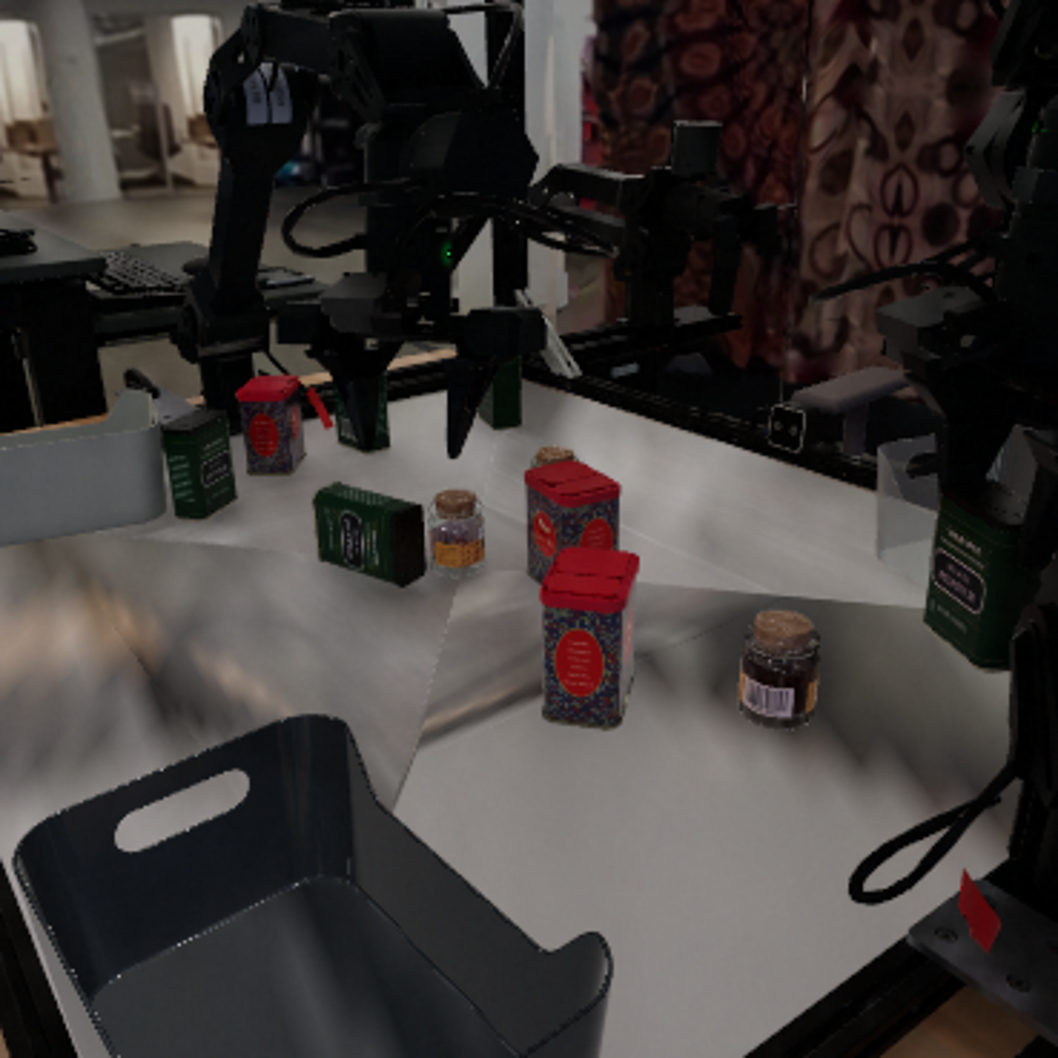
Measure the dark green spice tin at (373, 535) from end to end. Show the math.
Real span ≈ 8.8 cm
Edges: (313, 519), (423, 549)
Apparent span = sqrt((423 - 313)^2 + (549 - 519)^2) = 114 px
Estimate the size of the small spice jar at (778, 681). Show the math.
Real span ≈ 6.5 cm
Edges: (775, 730), (783, 611)
Apparent span = sqrt((783 - 775)^2 + (730 - 611)^2) = 119 px
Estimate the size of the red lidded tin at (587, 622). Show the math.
Real span ≈ 10.1 cm
Edges: (585, 727), (590, 547)
Apparent span = sqrt((590 - 585)^2 + (727 - 547)^2) = 180 px
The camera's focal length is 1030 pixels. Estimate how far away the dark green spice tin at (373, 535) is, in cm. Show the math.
Depth = focal length * real span / apparent span = 1030 * 8.8 / 114 = 79.5 cm
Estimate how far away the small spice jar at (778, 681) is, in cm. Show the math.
Depth = focal length * real span / apparent span = 1030 * 6.5 / 119 = 56.3 cm
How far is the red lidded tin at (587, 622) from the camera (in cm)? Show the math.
Depth = focal length * real span / apparent span = 1030 * 10.1 / 180 = 57.8 cm
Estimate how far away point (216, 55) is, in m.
0.798
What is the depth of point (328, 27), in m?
0.646
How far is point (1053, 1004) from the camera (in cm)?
36.6
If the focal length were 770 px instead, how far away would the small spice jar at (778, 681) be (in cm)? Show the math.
Depth = focal length * real span / apparent span = 770 * 6.5 / 119 = 42.1 cm
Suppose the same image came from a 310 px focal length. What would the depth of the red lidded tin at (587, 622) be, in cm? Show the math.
Depth = focal length * real span / apparent span = 310 * 10.1 / 180 = 17.4 cm
